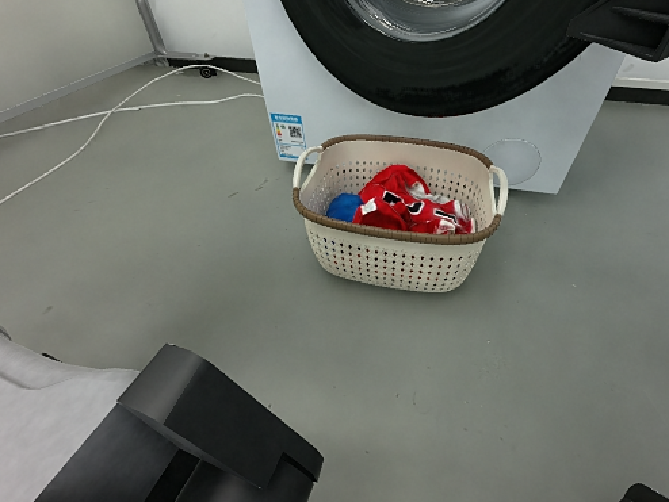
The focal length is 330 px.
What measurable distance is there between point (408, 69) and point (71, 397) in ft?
1.45

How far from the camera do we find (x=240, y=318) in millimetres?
526

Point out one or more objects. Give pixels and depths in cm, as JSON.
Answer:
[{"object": "beige laundry basket", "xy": [396, 244], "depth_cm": 42.7}]

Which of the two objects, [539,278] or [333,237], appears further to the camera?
[539,278]

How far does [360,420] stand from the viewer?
42.2 centimetres

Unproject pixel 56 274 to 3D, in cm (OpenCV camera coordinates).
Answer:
(-44.5, 2.5, 61.4)

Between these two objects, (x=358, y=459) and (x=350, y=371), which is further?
(x=350, y=371)

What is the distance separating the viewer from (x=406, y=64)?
0.41 metres

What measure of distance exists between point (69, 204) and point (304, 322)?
57.6 centimetres

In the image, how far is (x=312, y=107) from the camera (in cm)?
61.6

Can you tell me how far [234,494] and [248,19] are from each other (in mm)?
616

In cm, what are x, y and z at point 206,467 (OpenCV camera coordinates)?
(-6.0, 10.3, 19.3)

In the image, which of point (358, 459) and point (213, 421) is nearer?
point (213, 421)

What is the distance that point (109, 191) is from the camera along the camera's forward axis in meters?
0.76

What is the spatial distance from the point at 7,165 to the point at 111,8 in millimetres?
569

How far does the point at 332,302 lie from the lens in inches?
20.81

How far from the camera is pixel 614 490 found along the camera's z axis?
352 millimetres

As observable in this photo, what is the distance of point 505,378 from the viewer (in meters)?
0.43
